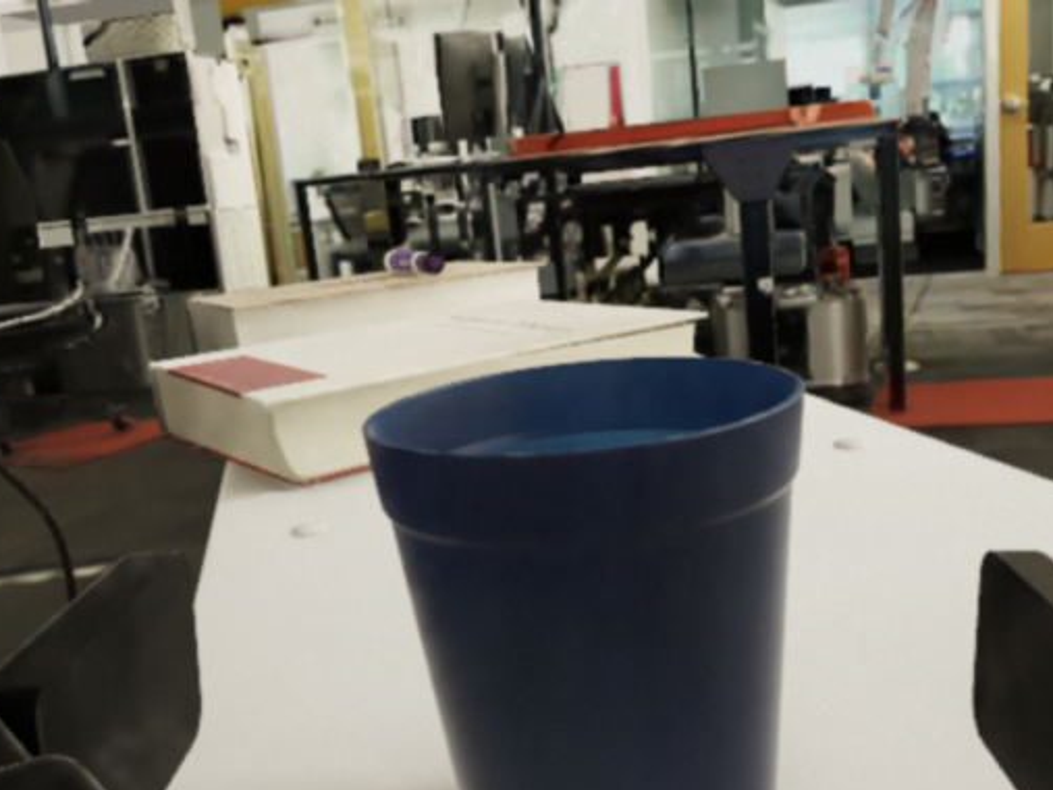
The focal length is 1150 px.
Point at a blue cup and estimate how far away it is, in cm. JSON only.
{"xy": [667, 578], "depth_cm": 16.9}
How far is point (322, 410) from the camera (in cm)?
50.1
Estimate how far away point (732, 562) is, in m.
0.174
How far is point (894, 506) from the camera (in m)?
0.395
